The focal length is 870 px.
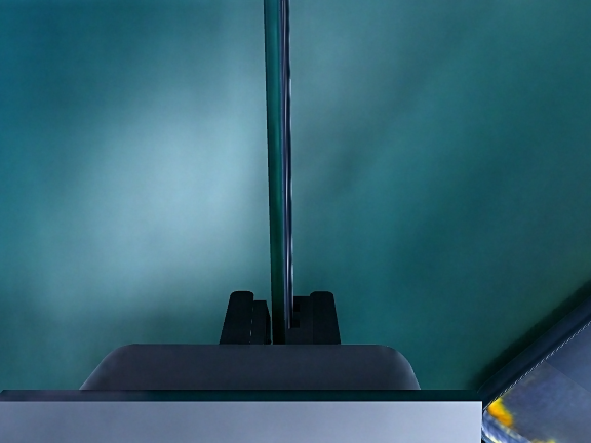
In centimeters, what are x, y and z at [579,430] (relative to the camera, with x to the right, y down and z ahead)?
(6.4, 4.7, 19.5)

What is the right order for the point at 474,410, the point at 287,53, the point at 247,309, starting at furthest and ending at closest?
1. the point at 247,309
2. the point at 287,53
3. the point at 474,410

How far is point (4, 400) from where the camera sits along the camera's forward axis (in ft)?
0.158

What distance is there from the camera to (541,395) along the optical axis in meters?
0.190

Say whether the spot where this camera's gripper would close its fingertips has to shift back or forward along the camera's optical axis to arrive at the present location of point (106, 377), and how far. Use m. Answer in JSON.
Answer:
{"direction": "back", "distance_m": 0.086}

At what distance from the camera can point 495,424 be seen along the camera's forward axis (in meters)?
0.194

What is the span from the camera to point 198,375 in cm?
5.7

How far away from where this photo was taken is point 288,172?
117 millimetres

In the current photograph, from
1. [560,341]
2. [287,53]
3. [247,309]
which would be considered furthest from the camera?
[560,341]

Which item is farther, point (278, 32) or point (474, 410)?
point (278, 32)

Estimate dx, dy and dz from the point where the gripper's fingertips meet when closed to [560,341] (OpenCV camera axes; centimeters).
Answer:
(5.6, 0.6, 3.2)

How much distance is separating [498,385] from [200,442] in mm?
145

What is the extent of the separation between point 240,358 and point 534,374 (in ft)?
0.456

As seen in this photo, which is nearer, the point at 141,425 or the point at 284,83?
the point at 141,425

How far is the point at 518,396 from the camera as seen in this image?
190mm

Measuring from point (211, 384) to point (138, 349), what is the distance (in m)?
0.010

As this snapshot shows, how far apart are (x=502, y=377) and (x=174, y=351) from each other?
5.23 inches

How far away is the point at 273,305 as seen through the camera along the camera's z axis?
137 mm

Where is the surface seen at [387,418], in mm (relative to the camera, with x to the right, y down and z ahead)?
(5, 11, 48)

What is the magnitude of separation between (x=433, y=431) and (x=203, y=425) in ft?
0.042

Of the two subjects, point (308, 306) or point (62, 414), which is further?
point (308, 306)

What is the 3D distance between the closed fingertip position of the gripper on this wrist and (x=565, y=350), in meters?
0.073

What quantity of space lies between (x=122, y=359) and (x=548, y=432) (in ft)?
0.512

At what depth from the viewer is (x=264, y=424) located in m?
0.048

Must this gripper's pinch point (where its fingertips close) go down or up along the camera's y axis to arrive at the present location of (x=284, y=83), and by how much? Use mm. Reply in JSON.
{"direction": "up", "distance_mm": 36}

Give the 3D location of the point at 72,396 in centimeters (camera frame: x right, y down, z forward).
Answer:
(-1.2, 1.0, 4.9)

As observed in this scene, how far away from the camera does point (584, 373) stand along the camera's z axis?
187 millimetres
